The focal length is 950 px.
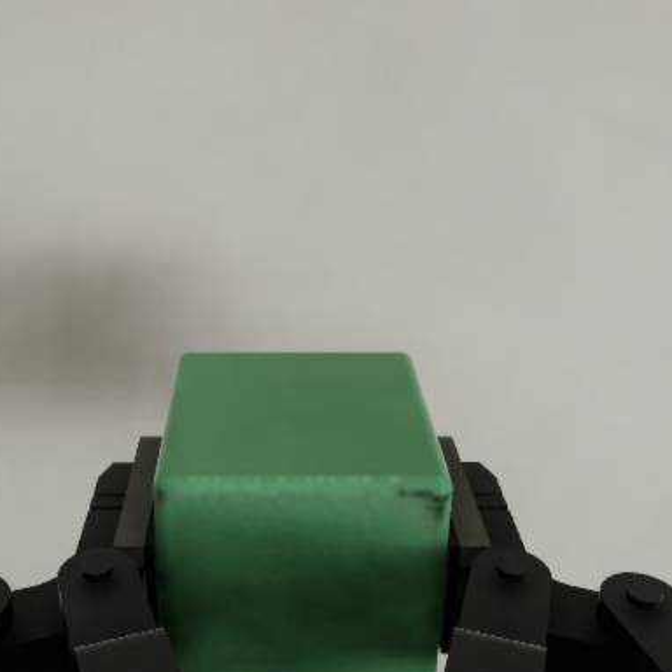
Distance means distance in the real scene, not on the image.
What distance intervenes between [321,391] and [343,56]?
0.090 m

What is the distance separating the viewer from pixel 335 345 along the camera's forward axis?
256mm

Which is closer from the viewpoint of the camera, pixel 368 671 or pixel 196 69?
pixel 368 671

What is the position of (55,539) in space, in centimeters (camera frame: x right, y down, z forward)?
(-8.2, 6.0, 27.8)

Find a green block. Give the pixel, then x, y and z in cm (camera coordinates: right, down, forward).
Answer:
(280, 455), at (-0.9, 1.9, 15.6)

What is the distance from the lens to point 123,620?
5.38 inches

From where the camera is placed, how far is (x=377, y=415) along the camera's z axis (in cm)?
16.9

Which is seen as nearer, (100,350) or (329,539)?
(329,539)

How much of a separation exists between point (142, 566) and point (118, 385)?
10.9cm

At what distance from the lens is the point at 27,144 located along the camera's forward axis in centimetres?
22.8

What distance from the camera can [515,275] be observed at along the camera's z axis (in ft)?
0.821

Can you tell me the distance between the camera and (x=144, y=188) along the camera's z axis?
234mm

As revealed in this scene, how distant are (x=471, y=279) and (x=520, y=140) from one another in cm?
3.8

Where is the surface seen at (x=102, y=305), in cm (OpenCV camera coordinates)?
(-6.2, -0.8, 24.7)

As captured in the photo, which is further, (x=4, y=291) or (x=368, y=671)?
(x=4, y=291)

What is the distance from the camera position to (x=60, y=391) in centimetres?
25.7

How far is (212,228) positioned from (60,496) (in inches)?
3.66

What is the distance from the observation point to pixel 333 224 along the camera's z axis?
0.241 m
